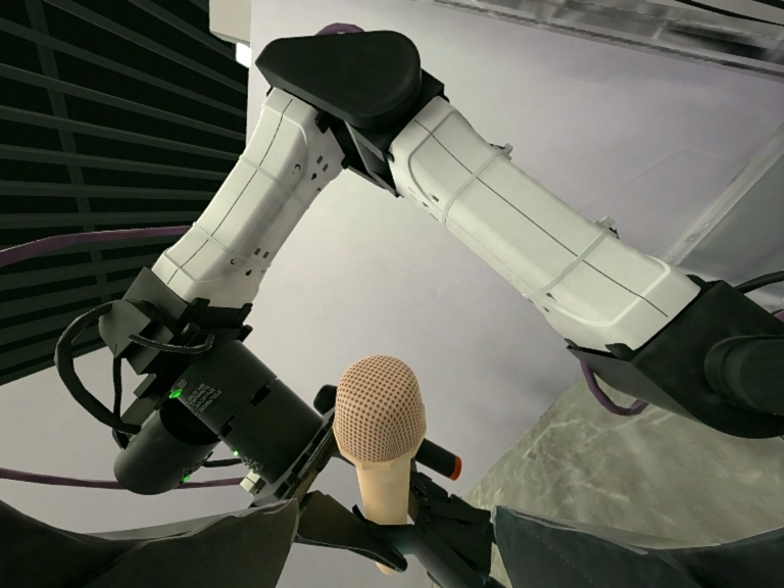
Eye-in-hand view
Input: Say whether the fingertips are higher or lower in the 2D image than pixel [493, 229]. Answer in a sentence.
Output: The fingertips are lower in the 2D image.
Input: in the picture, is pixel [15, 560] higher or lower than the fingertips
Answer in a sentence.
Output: Pixel [15, 560] is lower in the picture.
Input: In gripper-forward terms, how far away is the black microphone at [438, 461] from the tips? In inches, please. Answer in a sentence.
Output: The forward distance from the fingertips along the gripper's axis to the black microphone at [438, 461] is 9.6 inches.
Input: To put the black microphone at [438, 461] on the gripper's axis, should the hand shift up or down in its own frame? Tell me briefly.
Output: You'd move down.
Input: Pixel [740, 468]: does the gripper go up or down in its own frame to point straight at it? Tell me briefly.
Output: It's down in the gripper's frame.
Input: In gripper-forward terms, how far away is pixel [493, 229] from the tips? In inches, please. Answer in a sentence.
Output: The forward distance from the fingertips along the gripper's axis to pixel [493, 229] is 2.9 inches.
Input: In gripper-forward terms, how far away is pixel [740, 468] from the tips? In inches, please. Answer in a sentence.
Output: The forward distance from the fingertips along the gripper's axis to pixel [740, 468] is 3.6 inches.
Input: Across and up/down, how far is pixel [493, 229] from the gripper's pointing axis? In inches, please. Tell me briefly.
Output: Go 2.6 inches to the right and 4.5 inches up.
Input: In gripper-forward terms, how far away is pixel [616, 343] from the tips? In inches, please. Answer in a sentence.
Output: The forward distance from the fingertips along the gripper's axis to pixel [616, 343] is 1.8 inches.
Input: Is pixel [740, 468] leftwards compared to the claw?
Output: nope
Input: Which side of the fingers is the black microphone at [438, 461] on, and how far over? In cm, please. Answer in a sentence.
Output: The horizontal offset in the image from the tool tip to the black microphone at [438, 461] is 6.8 centimeters to the right.
